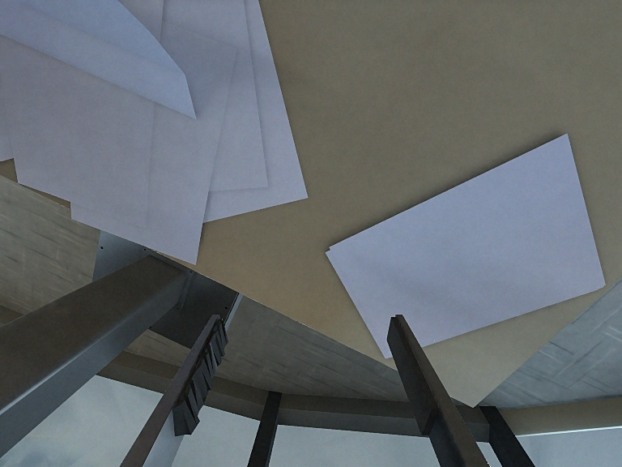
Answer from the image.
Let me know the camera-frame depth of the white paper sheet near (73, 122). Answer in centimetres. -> around 29.4 centimetres
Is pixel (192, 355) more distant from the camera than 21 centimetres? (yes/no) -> no
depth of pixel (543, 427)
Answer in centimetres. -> around 119.8 centimetres
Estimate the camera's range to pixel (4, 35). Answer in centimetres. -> around 26.9 centimetres
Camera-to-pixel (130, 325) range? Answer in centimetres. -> around 56.9 centimetres
